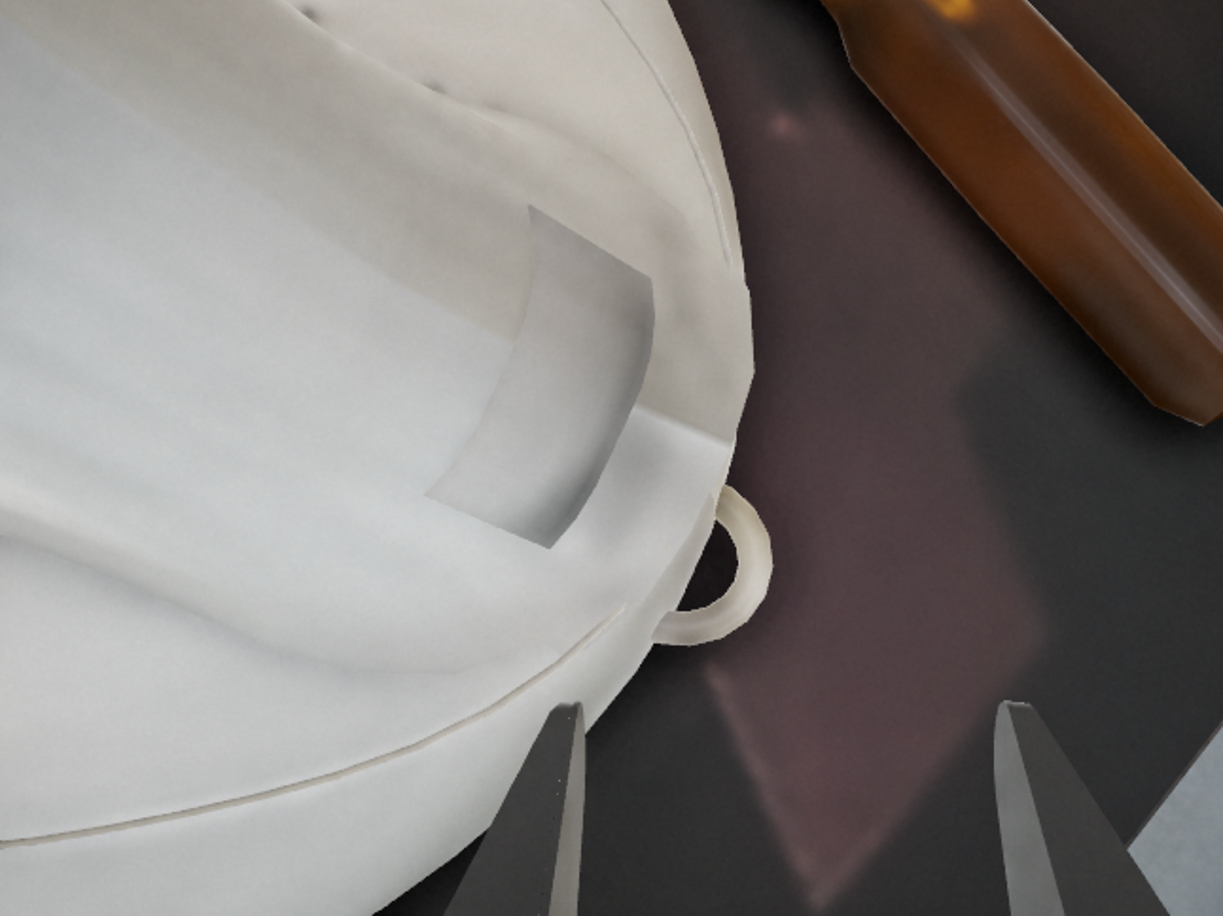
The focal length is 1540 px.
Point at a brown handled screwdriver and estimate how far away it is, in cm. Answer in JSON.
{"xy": [1163, 290], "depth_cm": 19.9}
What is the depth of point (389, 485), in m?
0.151
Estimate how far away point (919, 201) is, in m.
0.224
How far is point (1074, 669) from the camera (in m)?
0.209
